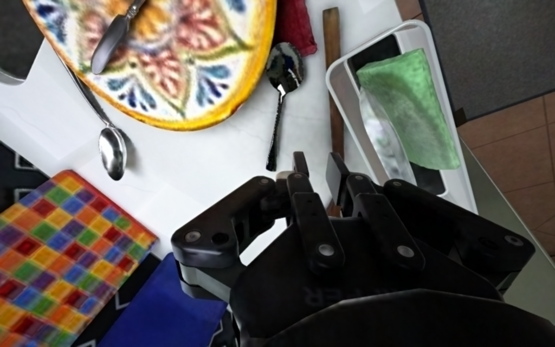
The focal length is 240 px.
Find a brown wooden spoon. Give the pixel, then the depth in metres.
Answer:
[331, 34], 0.210 metres

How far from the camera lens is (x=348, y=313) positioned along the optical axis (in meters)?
0.040

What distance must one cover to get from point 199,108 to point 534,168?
1.604 meters

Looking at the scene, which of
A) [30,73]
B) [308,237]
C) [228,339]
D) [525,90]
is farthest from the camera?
[525,90]

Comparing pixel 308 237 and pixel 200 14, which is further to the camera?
pixel 200 14

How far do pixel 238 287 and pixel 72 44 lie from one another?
342 millimetres

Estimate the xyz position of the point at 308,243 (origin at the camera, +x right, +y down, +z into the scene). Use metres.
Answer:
(0.010, 0.023, 0.077)

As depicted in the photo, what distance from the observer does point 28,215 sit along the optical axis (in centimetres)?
40.2

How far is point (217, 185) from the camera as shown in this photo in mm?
385

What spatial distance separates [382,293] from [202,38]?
0.827 feet

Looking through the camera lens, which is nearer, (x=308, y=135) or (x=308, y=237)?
(x=308, y=237)

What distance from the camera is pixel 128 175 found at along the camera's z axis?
424mm

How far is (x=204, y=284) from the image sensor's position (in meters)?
0.084

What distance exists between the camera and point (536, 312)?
478 mm

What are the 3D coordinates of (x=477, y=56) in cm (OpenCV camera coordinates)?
(78.8, -46.1, 92.8)

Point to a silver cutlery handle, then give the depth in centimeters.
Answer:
[105,51], 25.2 centimeters

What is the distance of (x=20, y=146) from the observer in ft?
1.463

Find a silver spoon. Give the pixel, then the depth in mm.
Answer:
(111, 155), 374 mm

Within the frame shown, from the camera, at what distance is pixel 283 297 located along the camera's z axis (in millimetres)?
67

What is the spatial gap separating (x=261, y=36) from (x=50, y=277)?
1.721 ft
